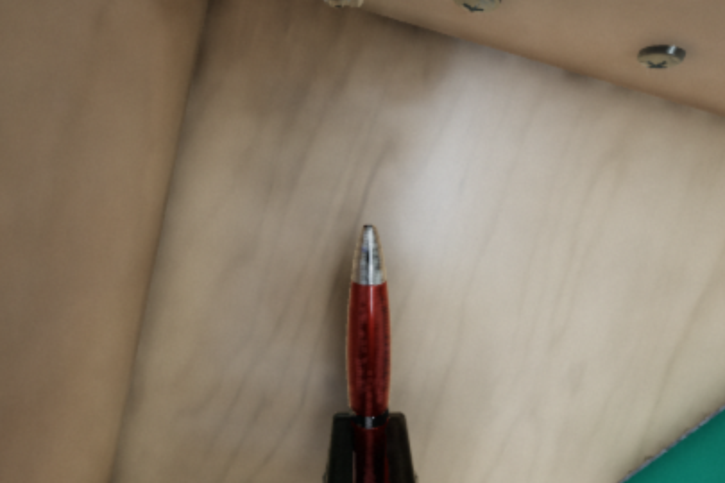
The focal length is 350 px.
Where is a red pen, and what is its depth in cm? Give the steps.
Location: (376, 398)
Edges: (345, 358), (391, 358)
Apparent span = 391 − 345 = 46 px
Actual span ≈ 1.3 cm
Distance = focal length × actual span / apparent span = 350 × 1.3 / 46 = 9.9 cm
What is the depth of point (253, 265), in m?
0.123
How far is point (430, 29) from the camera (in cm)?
11.2
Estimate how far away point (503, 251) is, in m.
0.122
